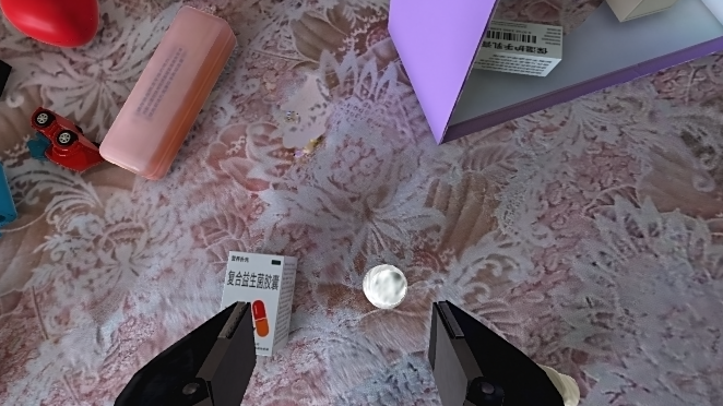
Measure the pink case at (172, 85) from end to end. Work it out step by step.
Real size ≈ 14.8 cm
Edge pixels: (127, 169), (212, 14)
Size in pixels = √((212 - 127)² + (169 - 14)²) = 177 px
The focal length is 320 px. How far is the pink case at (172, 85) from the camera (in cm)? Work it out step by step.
Distance = focal length × real size / size in pixels = 320 × 14.8 / 177 = 26.8 cm
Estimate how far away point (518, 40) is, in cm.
26.5
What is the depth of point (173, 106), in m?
0.26
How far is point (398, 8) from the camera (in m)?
0.27
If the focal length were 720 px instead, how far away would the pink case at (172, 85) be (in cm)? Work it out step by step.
Distance = focal length × real size / size in pixels = 720 × 14.8 / 177 = 60.2 cm
